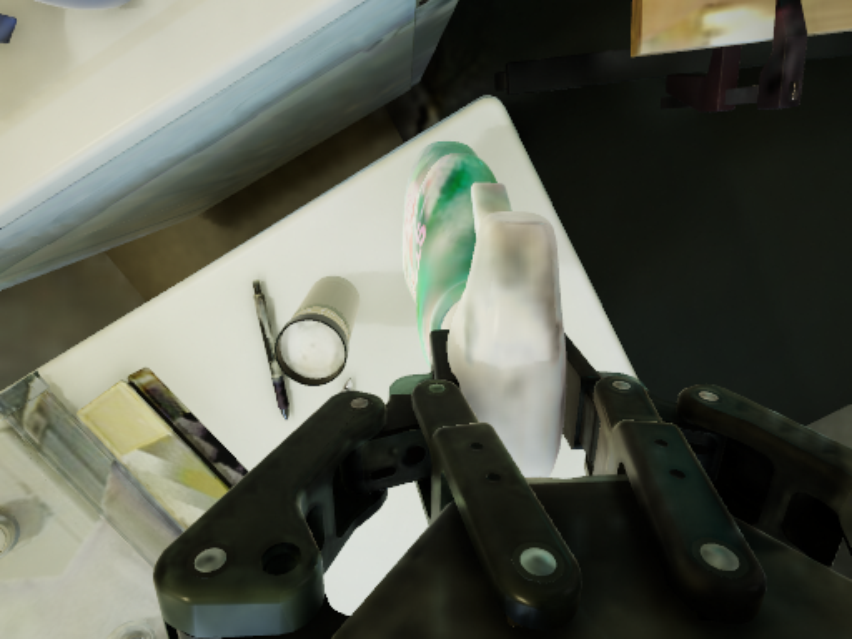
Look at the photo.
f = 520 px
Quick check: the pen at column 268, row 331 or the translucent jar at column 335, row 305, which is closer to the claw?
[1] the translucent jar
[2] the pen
[1] the translucent jar
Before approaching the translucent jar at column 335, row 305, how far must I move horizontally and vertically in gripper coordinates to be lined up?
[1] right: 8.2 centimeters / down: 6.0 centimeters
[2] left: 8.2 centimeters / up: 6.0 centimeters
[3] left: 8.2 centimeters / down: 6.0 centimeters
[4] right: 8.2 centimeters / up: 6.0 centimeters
[3] left: 8.2 centimeters / down: 6.0 centimeters
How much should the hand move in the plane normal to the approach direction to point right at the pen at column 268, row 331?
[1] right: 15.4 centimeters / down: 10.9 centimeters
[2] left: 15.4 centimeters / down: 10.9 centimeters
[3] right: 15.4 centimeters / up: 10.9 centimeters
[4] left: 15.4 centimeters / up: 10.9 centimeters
[2] left: 15.4 centimeters / down: 10.9 centimeters
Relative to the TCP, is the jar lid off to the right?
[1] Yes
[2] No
[2] No
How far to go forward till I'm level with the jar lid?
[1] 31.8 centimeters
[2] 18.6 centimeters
[2] 18.6 centimeters
